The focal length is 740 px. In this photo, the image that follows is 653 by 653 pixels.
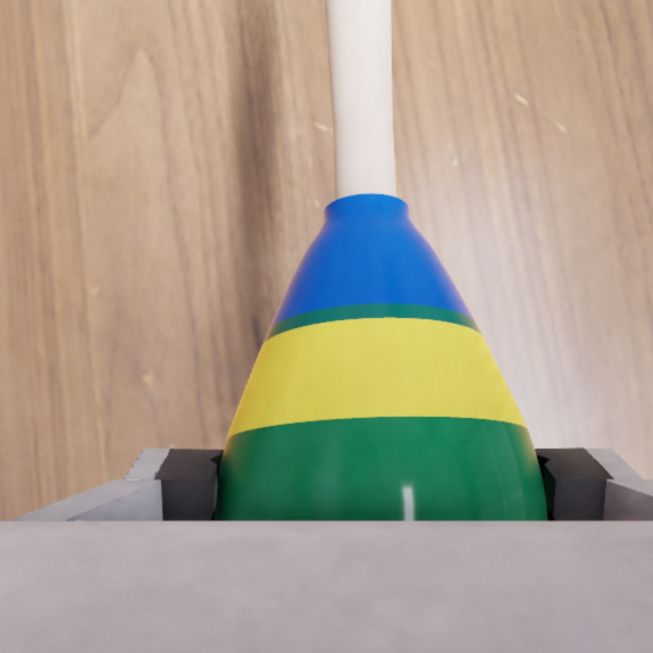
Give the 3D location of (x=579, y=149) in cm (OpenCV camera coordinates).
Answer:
(9.5, -6.7, 28.0)

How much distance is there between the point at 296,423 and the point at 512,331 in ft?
0.568

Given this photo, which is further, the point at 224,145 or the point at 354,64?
the point at 224,145

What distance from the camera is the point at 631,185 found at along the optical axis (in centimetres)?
27.8

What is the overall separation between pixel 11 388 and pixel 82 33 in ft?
0.450

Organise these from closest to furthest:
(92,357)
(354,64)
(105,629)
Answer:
(105,629) < (354,64) < (92,357)

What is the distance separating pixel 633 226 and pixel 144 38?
19.8 centimetres

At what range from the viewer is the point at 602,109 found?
28.2cm

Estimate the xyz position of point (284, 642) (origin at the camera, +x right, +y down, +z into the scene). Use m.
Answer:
(-0.004, 0.028, 0.065)

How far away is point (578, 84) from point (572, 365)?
10.8cm

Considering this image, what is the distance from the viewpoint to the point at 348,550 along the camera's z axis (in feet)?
0.263

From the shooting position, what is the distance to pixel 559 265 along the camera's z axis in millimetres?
274

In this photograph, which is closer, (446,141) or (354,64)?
(354,64)

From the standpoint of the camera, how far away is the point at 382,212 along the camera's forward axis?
13.8cm

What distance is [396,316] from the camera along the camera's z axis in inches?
4.75

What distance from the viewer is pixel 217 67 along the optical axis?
283 millimetres

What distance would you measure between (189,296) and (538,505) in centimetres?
17.9

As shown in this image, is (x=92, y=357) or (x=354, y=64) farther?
(x=92, y=357)

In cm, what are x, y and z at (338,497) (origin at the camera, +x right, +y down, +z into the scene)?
(0.2, 2.4, 10.6)

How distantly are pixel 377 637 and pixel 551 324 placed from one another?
0.724 ft

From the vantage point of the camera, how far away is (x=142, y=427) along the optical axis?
0.866 ft

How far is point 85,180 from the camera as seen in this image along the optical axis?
0.277 metres

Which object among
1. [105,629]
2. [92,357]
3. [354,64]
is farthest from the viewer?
[92,357]
